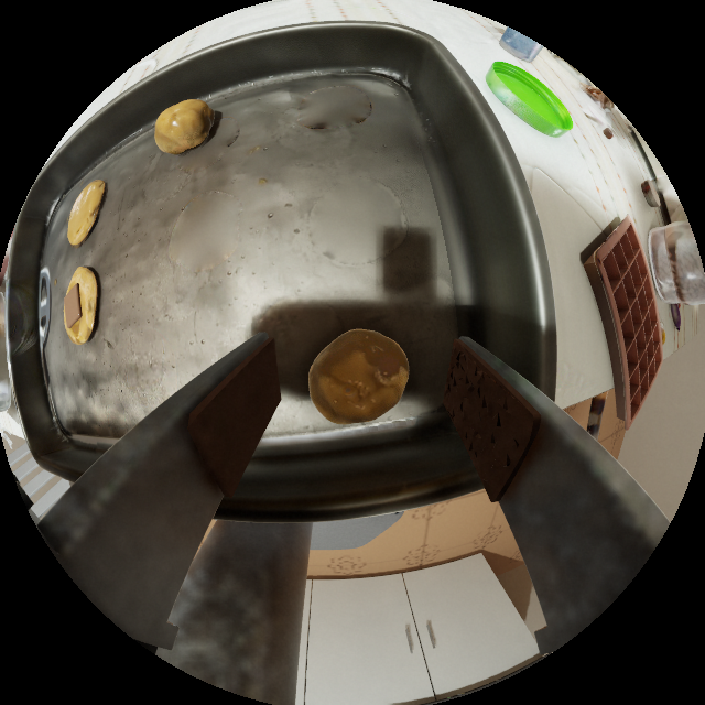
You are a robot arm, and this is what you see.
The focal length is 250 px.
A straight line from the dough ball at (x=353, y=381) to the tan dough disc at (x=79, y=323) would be 8.2 in long.
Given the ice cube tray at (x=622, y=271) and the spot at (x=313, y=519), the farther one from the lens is the ice cube tray at (x=622, y=271).
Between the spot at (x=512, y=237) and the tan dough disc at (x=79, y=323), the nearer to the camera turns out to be the spot at (x=512, y=237).
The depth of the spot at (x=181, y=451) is 1.4 in.
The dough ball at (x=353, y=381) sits 3.8 in from the camera.
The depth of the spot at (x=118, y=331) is 4.6 in.
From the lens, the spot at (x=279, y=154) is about 4.4 in away.
